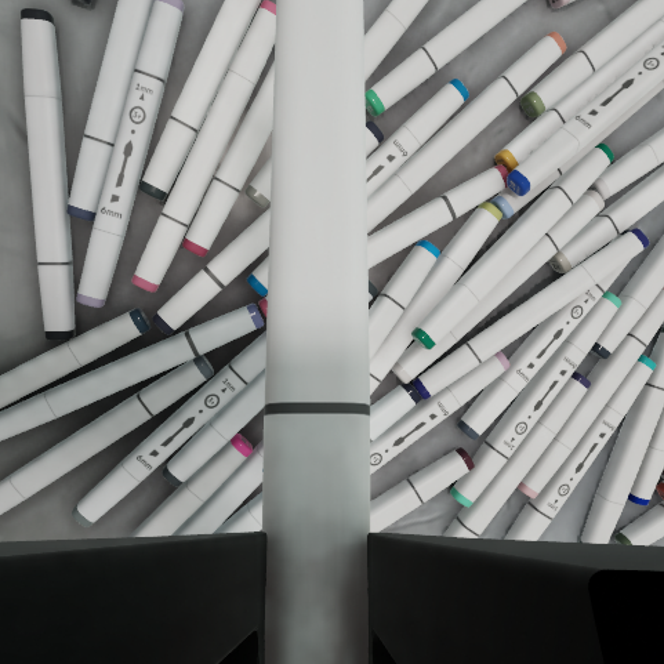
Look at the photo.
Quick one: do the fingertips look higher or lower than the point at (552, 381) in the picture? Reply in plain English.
The fingertips are lower in the picture.
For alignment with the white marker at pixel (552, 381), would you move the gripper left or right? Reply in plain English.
right
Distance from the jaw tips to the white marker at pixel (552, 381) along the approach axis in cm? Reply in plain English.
26.1 centimetres.
